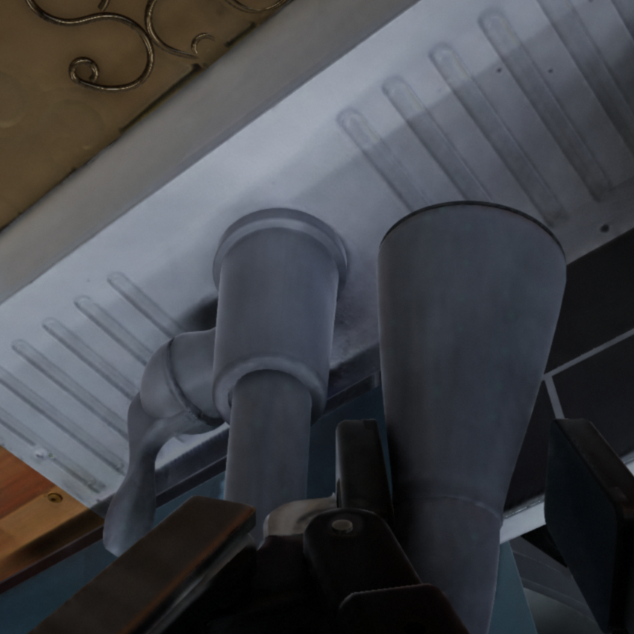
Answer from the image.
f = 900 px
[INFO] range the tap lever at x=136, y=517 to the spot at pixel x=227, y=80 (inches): 7
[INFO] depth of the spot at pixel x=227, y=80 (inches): 14
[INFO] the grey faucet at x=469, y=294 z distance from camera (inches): 6
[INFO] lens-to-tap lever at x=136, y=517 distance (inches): 11
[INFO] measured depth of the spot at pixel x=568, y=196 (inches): 13
